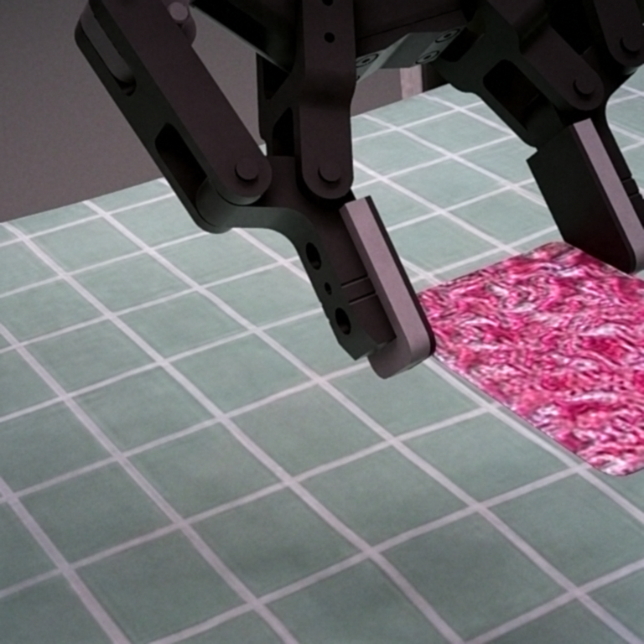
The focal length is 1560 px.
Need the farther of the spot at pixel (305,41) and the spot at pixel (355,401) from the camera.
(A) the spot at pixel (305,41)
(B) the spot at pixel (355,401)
B
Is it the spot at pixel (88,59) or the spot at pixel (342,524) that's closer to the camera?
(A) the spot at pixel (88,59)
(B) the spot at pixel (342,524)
A
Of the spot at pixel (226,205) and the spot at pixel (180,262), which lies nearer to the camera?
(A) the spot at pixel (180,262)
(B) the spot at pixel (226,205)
B
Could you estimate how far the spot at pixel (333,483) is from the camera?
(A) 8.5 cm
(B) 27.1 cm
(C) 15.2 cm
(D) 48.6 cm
D
